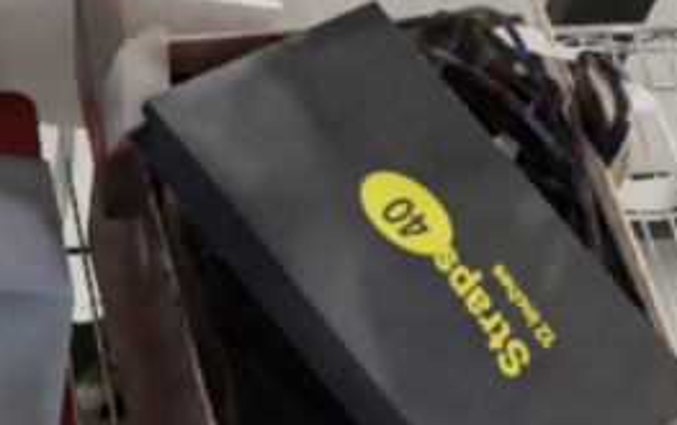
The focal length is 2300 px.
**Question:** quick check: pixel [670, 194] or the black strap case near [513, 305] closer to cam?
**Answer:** The black strap case near [513, 305]

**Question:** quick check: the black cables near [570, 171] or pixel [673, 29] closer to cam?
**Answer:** The black cables near [570, 171]

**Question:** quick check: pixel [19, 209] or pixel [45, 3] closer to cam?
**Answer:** Pixel [19, 209]

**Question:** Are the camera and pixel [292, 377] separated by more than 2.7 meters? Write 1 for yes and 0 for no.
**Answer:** 0

